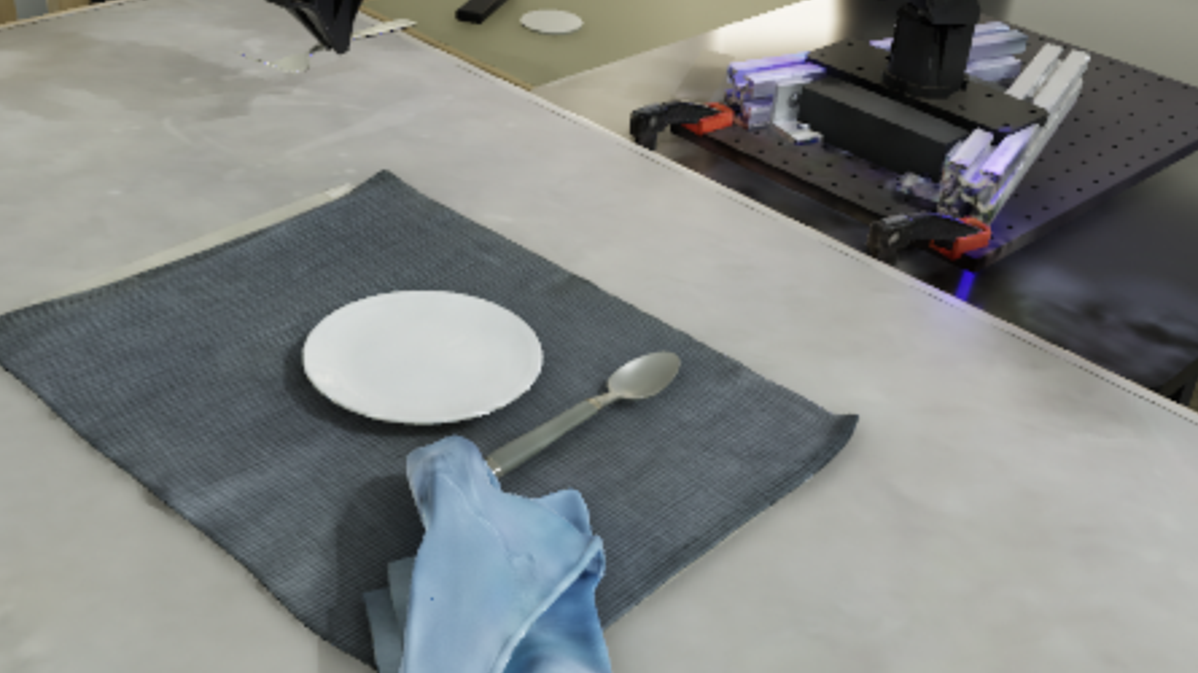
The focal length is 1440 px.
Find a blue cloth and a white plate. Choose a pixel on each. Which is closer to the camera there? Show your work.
Blue cloth: at (502, 558), depth ~ 66.6 cm
White plate: at (469, 353), depth ~ 85.8 cm
Depths: 66.6 < 85.8
Closer to the camera: blue cloth
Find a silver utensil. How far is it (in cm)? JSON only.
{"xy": [625, 380], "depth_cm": 85.3}
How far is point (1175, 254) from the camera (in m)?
1.09
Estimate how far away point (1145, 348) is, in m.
0.98
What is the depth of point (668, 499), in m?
0.77
